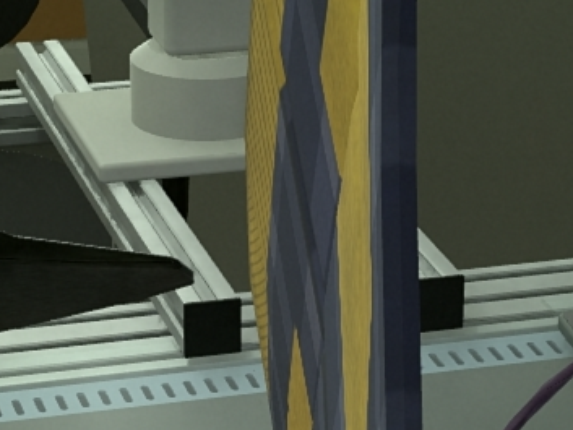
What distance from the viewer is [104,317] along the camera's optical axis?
144.3cm

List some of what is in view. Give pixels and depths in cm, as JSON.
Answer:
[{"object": "plaid cloth", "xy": [310, 197], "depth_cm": 44.3}]

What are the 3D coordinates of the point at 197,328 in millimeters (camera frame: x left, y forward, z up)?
(46, 1371, -58)

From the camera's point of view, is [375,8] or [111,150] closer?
[375,8]

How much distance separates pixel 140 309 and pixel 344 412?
105.2 centimetres

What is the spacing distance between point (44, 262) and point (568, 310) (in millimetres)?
860

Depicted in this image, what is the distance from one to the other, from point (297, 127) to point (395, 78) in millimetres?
148

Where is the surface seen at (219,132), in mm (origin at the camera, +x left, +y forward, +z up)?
(39, 1567, 49)

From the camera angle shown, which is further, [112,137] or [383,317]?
[112,137]

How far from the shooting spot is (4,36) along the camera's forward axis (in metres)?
2.487

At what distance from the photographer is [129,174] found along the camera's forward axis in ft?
5.029

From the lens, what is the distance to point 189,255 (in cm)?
143.2

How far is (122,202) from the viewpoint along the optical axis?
4.943 feet

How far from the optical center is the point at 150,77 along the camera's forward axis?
1.567 meters

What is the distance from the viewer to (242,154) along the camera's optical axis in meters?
1.549

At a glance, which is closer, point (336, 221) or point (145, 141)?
point (336, 221)

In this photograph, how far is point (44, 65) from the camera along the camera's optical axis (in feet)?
5.726

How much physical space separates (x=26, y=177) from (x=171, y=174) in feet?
3.075
